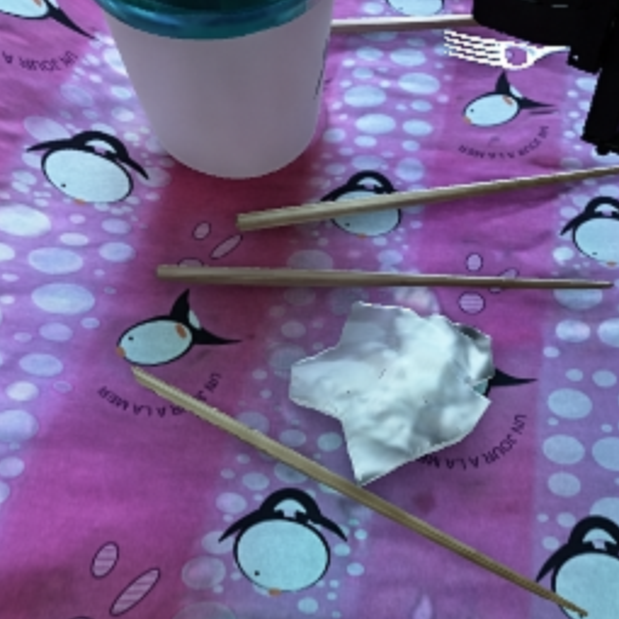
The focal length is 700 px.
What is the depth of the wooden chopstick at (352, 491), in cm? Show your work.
Physical size ≈ 22.9 cm
Opposite edges: (133, 374), (584, 616)
Size in pixels = √((584 − 133)² + (616 − 374)²) = 512 px
Distance = focal length × physical size / size in pixels = 700 × 22.9 / 512 = 31.3 cm
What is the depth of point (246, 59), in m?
0.315
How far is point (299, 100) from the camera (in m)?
0.361
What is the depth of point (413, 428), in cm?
31.4
